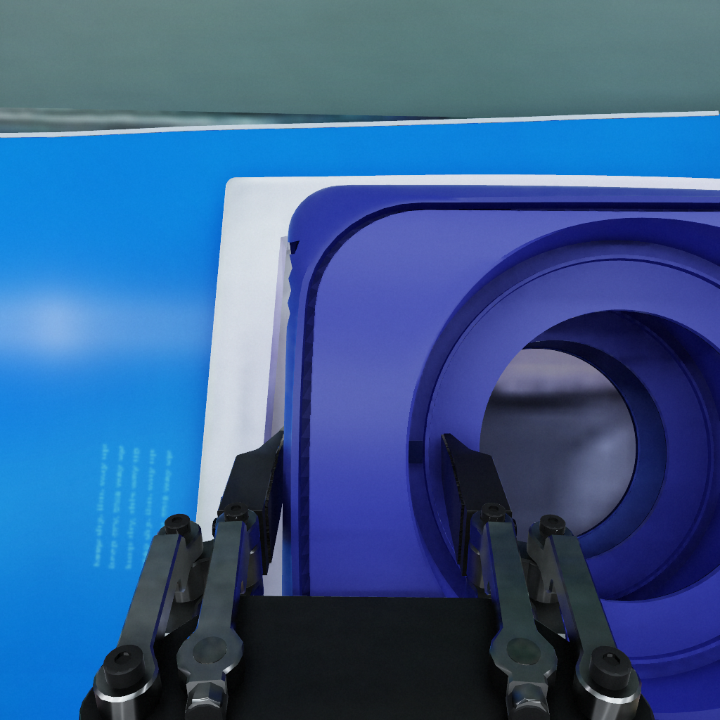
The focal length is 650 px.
Work out how far the spot at pixel (685, 412) is from the camera's viewpoint. Give it in cm.
Answer:
26.6 centimeters.
What's the z-distance of the spot at pixel (614, 254) from the camera in cm?
Answer:
20.5 centimeters.
Tell me if the spot at pixel (106, 641) is farther away than the spot at pixel (530, 709). (Y/N)
Answer:
Y.
How far away from the viewer does the spot at pixel (9, 216) sit in cm?
Answer:
35.8 centimeters.
the camera and the spot at pixel (275, 40) less than 64 centimeters apart? (Y/N)
Answer:
Y.
The spot at pixel (225, 67): less than 50 centimeters from camera? (Y/N)
Answer:
Y.
